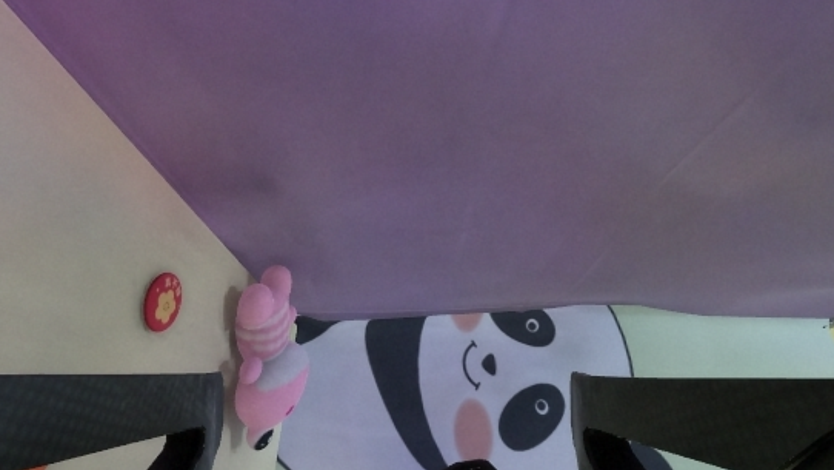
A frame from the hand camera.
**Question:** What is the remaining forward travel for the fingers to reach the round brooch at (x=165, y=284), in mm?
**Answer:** about 262 millimeters

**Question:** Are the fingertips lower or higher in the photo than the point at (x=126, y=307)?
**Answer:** lower

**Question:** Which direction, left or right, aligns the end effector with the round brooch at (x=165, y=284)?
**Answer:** left

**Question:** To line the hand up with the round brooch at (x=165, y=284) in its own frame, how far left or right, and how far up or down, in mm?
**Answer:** 206 millimeters to the left; 21 millimeters down

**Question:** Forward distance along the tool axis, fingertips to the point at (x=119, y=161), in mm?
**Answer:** about 211 millimeters

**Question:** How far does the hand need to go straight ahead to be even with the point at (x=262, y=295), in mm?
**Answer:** about 394 millimeters

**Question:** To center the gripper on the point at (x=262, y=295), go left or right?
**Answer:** left

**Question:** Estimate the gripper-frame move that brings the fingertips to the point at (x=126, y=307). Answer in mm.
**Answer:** 214 millimeters to the left; 33 millimeters down; 226 millimeters forward

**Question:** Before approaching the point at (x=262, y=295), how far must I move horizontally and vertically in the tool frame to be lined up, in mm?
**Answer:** 169 millimeters to the left; 58 millimeters down

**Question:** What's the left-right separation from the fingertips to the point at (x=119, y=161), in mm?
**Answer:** 212 millimeters to the left

